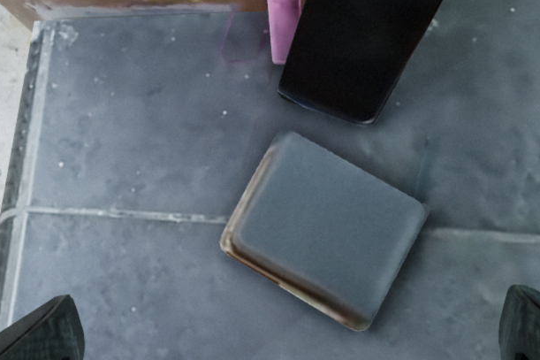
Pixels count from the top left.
How do I reposition the tool tip sideways and up or down so it's aimed at the black phone at pixel [377, 16]? Reply in plain English. -> To point right at the black phone at pixel [377, 16], I need to shift 0.058m to the right and 0.018m up.
Relative to the TCP, is the grey rounded rectangular block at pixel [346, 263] off to the right? -> Yes
In order to align with point [372, 65], should the arm translate left or right? Reply in plain English. -> In this image, point [372, 65] sits on the gripper's right.
How much reach is still needed along the approach axis to get level with the black phone at pixel [377, 16]? Reply in plain English. -> The forward offset of the black phone at pixel [377, 16] from the gripper's fingertips along the tool axis is 0.209m.
L/R offset to point [241, 235] from the tips? Reply in plain English. -> Lining my fingers up with point [241, 235] takes a sideways move of 0.016m to the left.
